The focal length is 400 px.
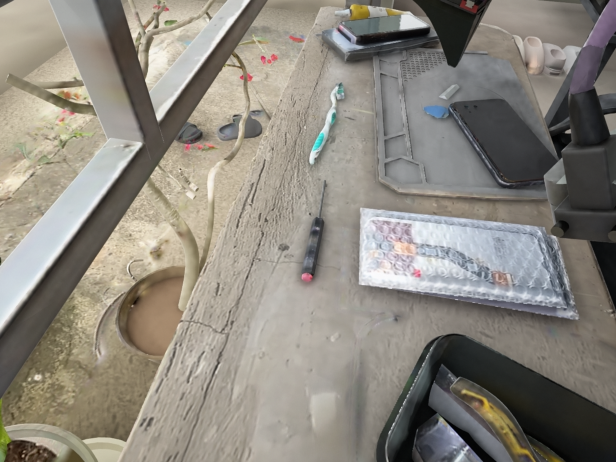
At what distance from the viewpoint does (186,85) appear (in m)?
0.318

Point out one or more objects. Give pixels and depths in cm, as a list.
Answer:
- potted plant [155, 303]: 104.6 cm
- black phone [415, 27]: 67.1 cm
- dark screwdriver [315, 230]: 39.6 cm
- black rounded rectangular slab [497, 120]: 52.2 cm
- bubble wrapped packet [484, 268]: 34.6 cm
- flat rectangular box [344, 51]: 63.4 cm

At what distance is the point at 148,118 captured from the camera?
0.267 metres

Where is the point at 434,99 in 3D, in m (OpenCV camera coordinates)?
(0.182, -0.189, 0.572)

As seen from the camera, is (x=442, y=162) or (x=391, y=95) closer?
(x=442, y=162)

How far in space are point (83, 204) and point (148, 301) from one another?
0.897 meters

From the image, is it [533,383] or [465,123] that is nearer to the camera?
[533,383]

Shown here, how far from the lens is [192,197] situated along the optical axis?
89.7 cm

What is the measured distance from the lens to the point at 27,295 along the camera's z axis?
0.612 feet

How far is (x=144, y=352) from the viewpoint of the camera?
0.959 m

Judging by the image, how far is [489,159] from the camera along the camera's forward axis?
0.473m

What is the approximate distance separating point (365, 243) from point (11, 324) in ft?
0.870

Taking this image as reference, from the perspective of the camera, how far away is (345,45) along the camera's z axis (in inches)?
25.50

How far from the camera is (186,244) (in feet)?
2.823

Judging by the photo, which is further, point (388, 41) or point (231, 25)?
point (388, 41)

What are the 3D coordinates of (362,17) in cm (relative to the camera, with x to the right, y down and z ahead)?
(10.0, -39.4, 73.3)

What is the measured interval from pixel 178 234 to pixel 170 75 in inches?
21.55

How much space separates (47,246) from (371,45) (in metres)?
0.588
